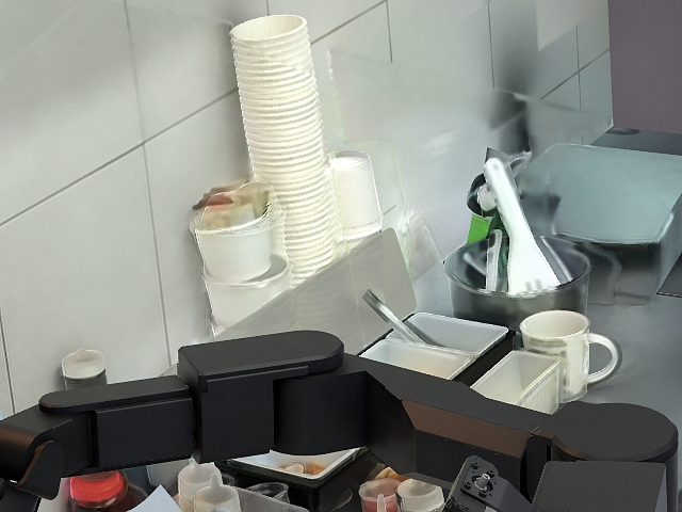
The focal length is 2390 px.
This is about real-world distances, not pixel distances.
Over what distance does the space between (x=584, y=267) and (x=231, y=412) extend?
37.26 inches

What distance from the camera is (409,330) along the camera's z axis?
3.096 metres

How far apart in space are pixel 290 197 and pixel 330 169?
0.273 feet

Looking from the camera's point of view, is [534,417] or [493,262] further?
[493,262]

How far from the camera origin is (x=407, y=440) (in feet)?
7.796

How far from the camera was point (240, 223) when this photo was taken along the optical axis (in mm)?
2936

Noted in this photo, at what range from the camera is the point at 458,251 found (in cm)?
325.6

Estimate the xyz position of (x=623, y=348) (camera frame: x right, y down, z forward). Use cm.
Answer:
(38.3, 12.5, 324.1)

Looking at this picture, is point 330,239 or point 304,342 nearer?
point 304,342

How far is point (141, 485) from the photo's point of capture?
2.841 meters

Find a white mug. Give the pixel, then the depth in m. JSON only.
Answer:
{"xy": [561, 336], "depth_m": 3.145}

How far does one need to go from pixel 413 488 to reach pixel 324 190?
56.8 cm

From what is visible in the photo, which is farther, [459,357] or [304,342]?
[459,357]

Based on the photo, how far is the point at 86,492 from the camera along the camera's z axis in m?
2.785

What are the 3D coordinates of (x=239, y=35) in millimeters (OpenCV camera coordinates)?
(-127, -275, 2993)

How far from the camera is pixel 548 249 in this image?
10.786ft

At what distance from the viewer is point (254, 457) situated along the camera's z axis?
2.886 meters

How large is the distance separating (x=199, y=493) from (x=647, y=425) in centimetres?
57.4
